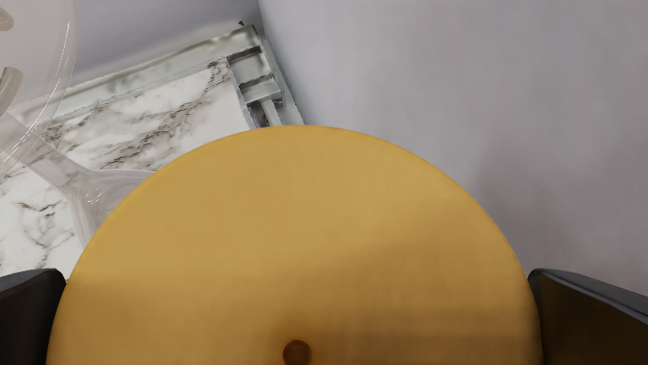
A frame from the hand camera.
Q: Distance of point column 162, row 187 relative to point column 507, row 346? Use millimetres. Just the number.
A: 61
Q: Camera-to-point column 162, row 187 range? Use millimetres. Just the number.
A: 102
Q: Is point column 355, row 342 more than 50 millimetres from where the picture was taken? (yes/no)
A: yes
Q: What's the camera's distance to point column 41, row 282? Use millimetres. Just the number.
A: 95
Q: Estimate the camera's range to point column 265, row 298. Use millimetres. Just the number.
A: 99
Q: How far into the scene is point column 118, row 213, counting from the camera? Use millimetres. Just the number.
A: 100
Q: distance camera point column 507, row 346
Use millimetres. Just the number.
A: 93
